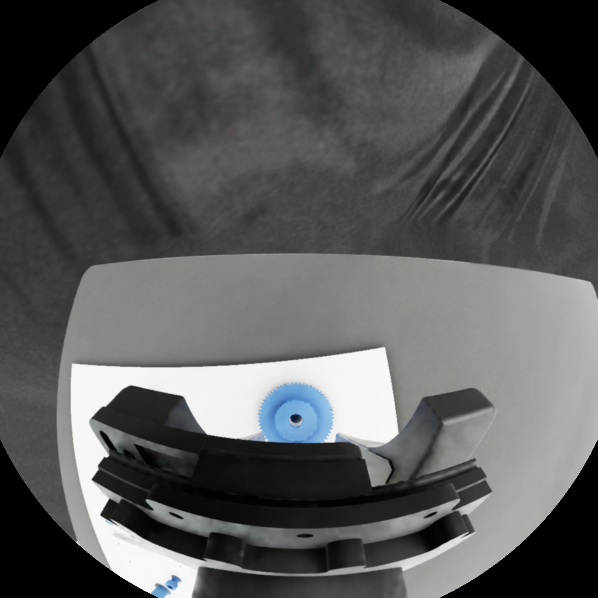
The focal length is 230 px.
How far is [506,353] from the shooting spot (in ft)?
0.654

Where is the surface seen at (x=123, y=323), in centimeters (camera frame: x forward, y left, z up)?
(21.7, 21.2, -3.0)

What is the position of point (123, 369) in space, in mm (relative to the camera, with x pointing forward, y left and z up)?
(188, 191, -77)

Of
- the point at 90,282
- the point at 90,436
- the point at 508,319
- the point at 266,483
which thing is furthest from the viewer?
the point at 90,282

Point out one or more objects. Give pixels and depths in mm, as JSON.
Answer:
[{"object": "blue gear", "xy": [310, 413], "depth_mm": 161}]

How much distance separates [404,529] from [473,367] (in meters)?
0.253

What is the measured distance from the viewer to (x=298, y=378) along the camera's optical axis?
0.191 m

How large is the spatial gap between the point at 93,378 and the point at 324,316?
0.284m

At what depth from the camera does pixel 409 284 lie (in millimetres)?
237

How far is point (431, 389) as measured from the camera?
0.624 ft

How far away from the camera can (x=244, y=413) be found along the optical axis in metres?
0.178

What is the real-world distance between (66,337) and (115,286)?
0.398 feet

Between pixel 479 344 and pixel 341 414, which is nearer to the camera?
pixel 341 414

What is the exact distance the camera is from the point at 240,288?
0.235 meters

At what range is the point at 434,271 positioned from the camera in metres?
0.244

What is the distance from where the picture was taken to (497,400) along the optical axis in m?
0.178

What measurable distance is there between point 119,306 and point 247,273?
17.6 cm

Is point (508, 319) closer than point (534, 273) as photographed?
Yes
